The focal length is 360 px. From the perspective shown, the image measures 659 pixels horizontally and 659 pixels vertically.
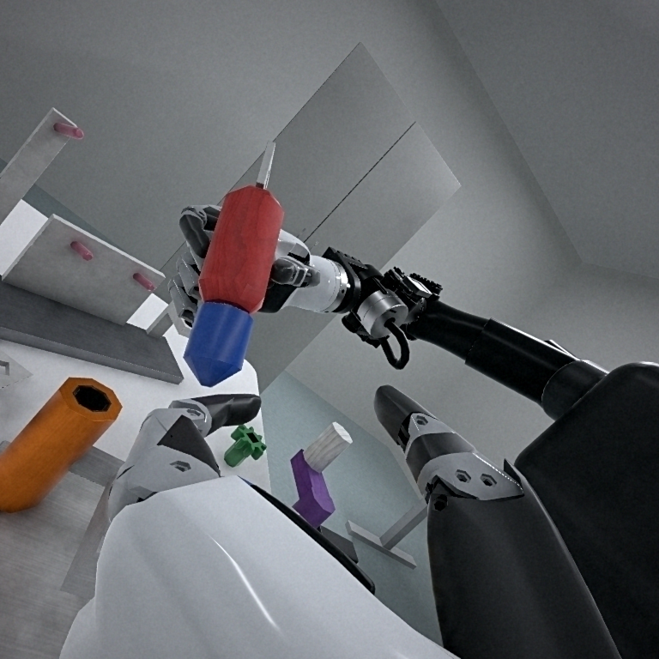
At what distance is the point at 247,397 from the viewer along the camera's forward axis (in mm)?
132

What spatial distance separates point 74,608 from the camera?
0.205 meters

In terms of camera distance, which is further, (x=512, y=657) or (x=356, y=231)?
(x=356, y=231)

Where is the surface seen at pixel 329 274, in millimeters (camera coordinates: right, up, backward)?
(0, 53, -343)

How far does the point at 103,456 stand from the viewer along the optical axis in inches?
9.34

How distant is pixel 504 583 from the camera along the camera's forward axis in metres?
0.075

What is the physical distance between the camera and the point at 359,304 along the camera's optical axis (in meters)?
0.430

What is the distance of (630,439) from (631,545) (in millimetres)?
100

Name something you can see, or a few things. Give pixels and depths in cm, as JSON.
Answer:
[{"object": "rack", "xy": [85, 316], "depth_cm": 42.7}, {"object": "green rotor", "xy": [248, 439], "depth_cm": 42.7}, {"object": "crank", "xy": [329, 442], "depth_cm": 23.5}, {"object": "red faceted cylinder", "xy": [233, 249], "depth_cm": 19.3}, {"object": "cap", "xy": [224, 338], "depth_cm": 18.0}]

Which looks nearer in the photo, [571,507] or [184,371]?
[571,507]

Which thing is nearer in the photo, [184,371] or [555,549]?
[555,549]

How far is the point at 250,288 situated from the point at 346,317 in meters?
0.265

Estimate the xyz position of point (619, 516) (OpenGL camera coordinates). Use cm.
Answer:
(27.2, -17.5, -33.5)

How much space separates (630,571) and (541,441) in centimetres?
14.0

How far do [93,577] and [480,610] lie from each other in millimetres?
170

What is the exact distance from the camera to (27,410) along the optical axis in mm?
292

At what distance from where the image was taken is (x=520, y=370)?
1.752 feet

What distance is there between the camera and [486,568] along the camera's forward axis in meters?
0.078
